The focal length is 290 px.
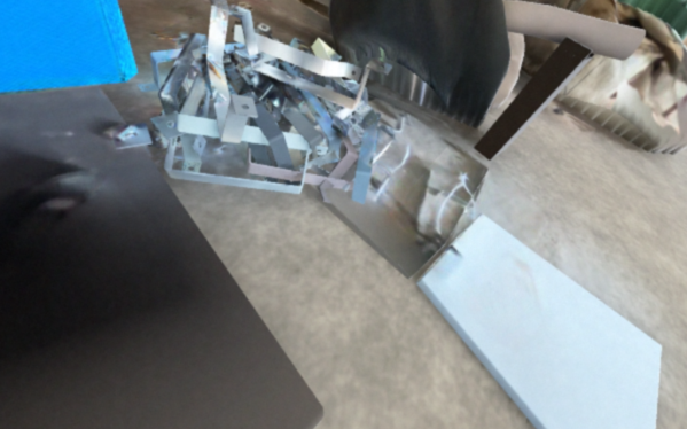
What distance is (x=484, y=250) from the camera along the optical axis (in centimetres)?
38.2

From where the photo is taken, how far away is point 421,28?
0.45 meters

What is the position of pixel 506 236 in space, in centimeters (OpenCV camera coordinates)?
(22.7, 3.1, 41.4)

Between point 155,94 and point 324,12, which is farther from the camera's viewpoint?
point 324,12

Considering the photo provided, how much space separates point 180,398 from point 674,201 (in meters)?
1.09

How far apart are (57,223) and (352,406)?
0.815ft

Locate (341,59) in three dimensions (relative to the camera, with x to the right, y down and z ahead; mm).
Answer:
(-5, -271, 500)

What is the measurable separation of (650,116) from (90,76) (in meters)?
1.19

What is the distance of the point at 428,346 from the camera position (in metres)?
0.29

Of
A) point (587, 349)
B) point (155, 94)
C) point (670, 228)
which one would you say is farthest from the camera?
point (670, 228)

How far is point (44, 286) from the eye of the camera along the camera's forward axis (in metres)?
0.16

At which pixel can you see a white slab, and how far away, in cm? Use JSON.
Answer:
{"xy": [552, 355], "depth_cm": 31.6}

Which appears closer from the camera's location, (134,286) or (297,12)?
(134,286)

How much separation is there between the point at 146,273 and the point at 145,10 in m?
0.56

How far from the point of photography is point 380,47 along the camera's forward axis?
471 millimetres

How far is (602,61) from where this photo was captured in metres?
0.76

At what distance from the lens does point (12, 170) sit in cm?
19.5

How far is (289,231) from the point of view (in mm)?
319

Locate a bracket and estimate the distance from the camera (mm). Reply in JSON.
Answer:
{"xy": [310, 135], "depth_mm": 332}
